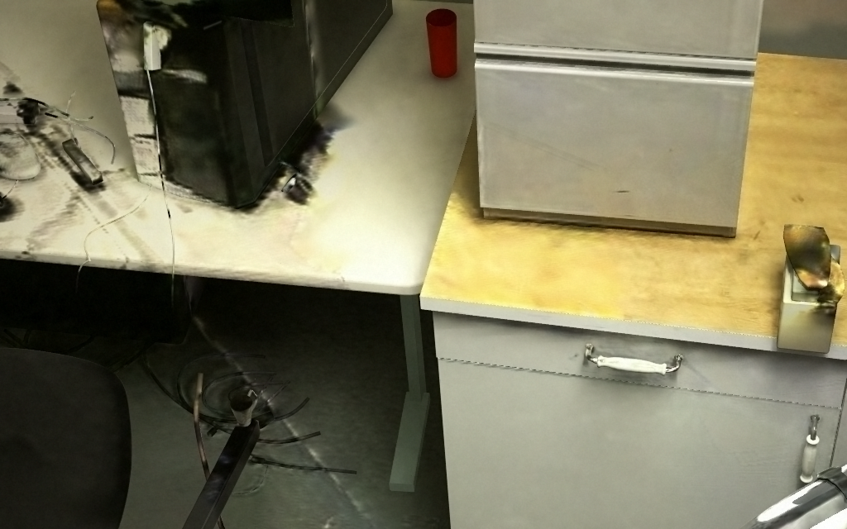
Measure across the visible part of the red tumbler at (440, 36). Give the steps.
Physical size ~ 12.9 cm
Edge pixels: (440, 8), (442, 77)
Apparent size = sqrt((442 - 440)**2 + (77 - 8)**2) = 69 px
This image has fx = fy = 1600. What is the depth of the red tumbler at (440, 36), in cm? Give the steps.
Distance = focal length * physical size / apparent size = 1600 * 12.9 / 69 = 299.1 cm
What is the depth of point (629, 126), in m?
2.23
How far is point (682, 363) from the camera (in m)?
2.35
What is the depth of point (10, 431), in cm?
278.9
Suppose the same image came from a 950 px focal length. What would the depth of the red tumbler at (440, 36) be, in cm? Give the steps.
Distance = focal length * physical size / apparent size = 950 * 12.9 / 69 = 177.6 cm
